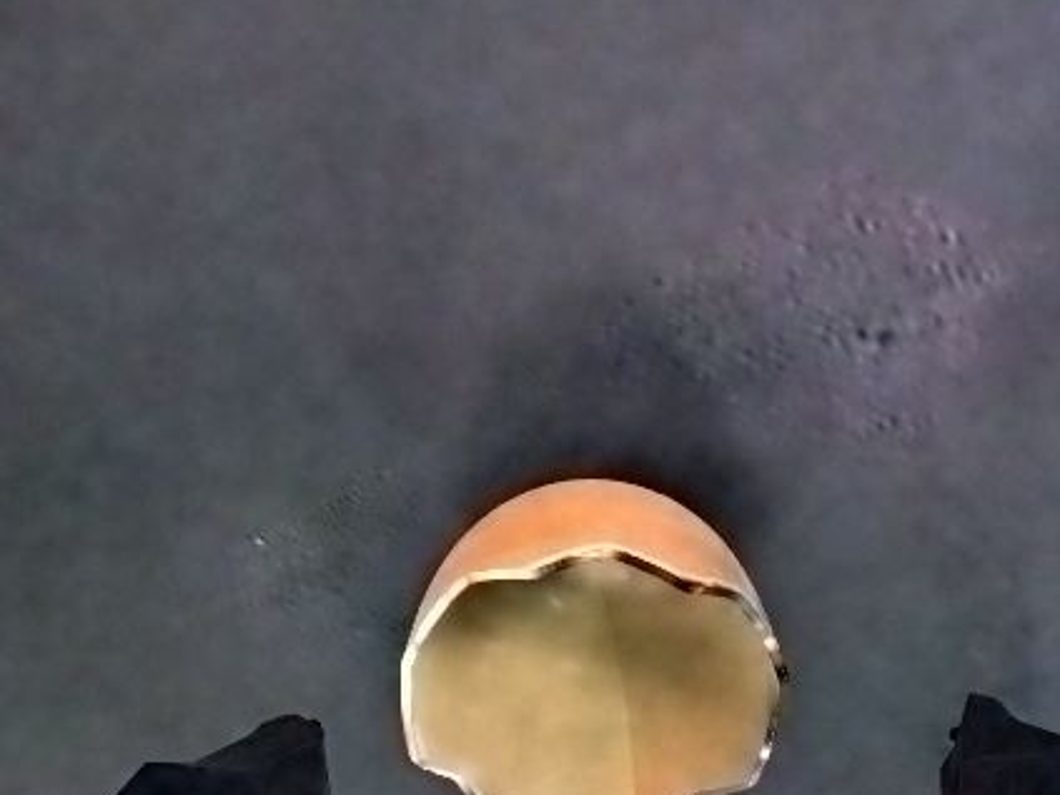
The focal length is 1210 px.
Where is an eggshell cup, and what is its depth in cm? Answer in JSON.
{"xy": [627, 610], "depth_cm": 15.4}
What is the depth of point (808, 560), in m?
0.157
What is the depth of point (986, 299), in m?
0.141
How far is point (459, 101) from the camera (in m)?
0.130
